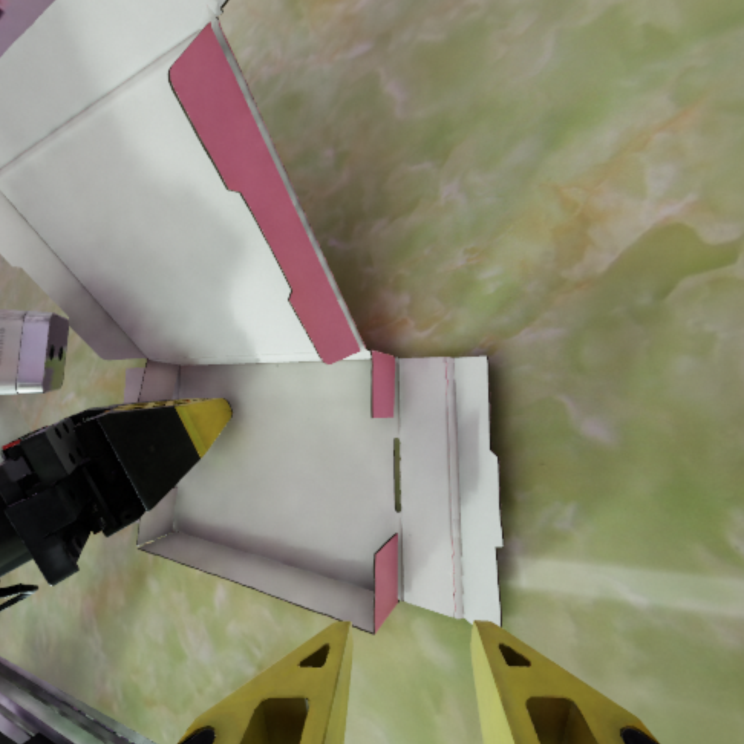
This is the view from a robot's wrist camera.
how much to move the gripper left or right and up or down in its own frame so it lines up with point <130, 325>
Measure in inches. Left by 7.3 in / up by 1.5 in.
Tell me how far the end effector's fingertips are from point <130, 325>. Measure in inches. Approx. 9.7 in.
